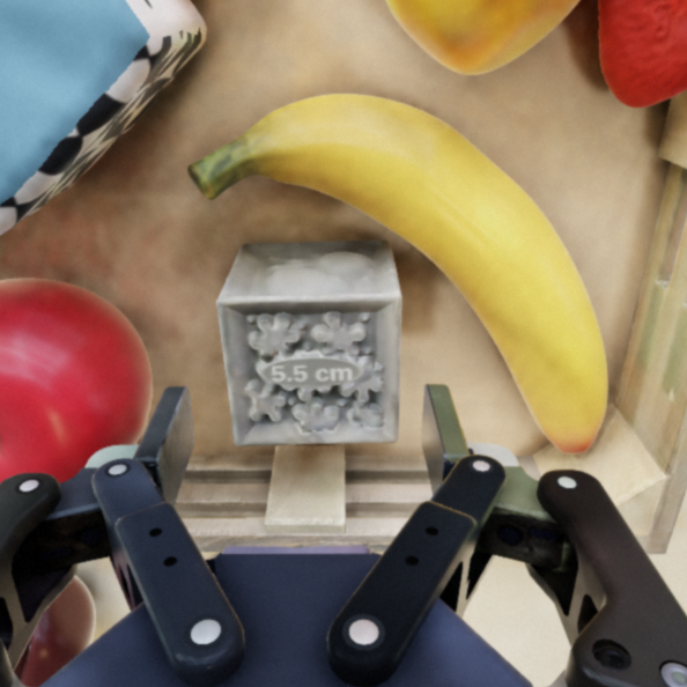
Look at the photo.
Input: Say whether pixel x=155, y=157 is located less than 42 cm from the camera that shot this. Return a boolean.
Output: True
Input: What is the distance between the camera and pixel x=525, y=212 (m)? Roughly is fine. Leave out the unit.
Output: 0.20
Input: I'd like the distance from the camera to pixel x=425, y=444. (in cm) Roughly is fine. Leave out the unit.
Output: 19
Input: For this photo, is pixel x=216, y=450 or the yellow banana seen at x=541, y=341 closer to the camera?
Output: yellow banana seen at x=541, y=341
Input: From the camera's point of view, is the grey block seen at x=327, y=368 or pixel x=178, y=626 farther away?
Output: grey block seen at x=327, y=368
